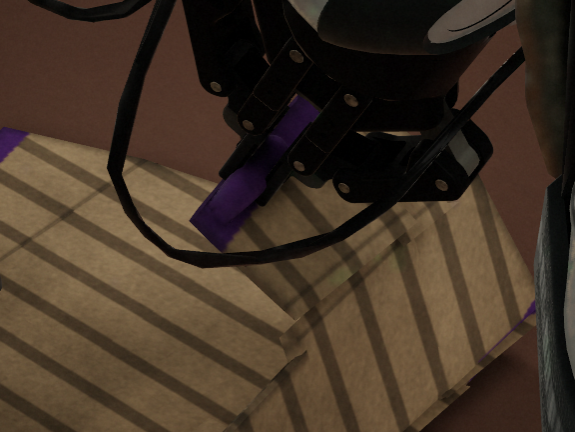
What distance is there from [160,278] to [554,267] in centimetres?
82.6

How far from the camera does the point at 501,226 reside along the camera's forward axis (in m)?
1.263

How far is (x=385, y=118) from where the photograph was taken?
110.1 cm

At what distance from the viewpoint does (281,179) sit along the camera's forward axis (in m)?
1.161

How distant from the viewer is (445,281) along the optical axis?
124.0cm

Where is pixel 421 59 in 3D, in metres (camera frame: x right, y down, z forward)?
(0.045, -0.053, 1.040)

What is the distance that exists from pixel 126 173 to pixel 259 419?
26.3 centimetres

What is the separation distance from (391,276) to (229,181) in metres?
0.085

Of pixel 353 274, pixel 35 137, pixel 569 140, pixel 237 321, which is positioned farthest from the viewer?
pixel 35 137

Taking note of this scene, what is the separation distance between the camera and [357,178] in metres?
1.132

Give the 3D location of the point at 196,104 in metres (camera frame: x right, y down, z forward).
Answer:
(-0.043, -0.053, 1.453)

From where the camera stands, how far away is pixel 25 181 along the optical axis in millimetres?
1395

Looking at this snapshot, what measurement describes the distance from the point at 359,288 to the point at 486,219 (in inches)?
3.25

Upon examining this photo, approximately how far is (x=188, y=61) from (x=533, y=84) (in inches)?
37.60

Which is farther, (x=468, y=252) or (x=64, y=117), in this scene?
(x=64, y=117)

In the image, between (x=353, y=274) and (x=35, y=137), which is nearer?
(x=353, y=274)

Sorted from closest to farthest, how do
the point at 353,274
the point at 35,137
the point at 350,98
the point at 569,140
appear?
the point at 569,140 < the point at 350,98 < the point at 353,274 < the point at 35,137

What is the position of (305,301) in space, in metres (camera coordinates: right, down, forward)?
(0.007, 0.033, 1.171)

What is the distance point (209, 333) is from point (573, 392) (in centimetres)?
81.7

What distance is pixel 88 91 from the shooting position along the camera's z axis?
1.459 metres

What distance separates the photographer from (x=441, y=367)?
1.246 metres

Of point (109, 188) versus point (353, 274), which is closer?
point (353, 274)

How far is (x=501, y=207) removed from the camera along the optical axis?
4.579 ft
